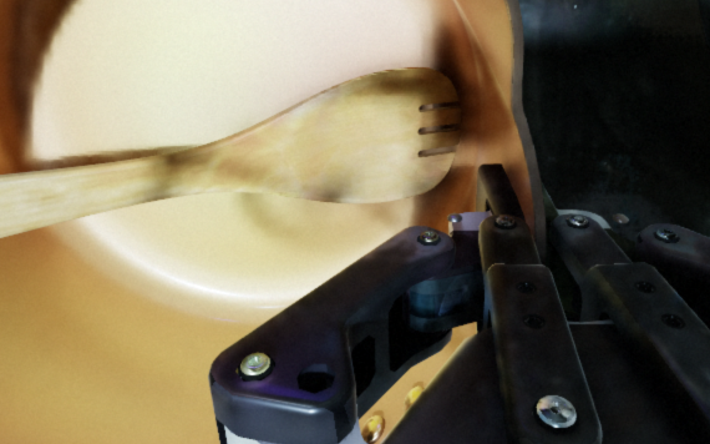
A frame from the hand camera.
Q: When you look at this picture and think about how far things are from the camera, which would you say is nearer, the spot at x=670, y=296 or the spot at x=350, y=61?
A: The spot at x=670, y=296
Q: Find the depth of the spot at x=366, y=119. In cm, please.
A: 21.5 centimeters
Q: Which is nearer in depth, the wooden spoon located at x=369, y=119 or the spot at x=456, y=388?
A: The spot at x=456, y=388
